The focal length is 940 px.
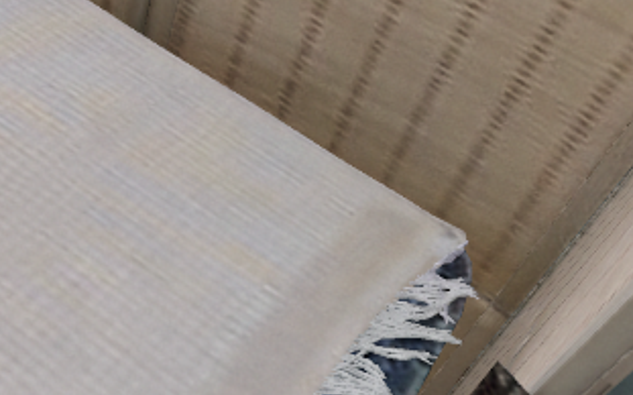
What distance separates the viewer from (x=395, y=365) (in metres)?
0.621

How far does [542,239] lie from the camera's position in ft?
3.463

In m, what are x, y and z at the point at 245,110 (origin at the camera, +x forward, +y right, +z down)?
(0.723, -0.056, -0.067)

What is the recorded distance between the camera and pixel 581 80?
2.953 feet

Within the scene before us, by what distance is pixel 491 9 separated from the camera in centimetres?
86.3

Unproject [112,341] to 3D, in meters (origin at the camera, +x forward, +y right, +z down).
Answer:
(0.566, -0.123, 0.086)

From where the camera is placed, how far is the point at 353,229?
68.0 cm

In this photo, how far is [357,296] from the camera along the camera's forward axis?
0.644 m

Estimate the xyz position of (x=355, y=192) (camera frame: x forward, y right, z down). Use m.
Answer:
(0.703, 0.027, -0.005)

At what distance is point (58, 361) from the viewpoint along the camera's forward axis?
1.795ft

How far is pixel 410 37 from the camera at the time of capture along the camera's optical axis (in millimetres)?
904

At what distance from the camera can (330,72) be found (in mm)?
954
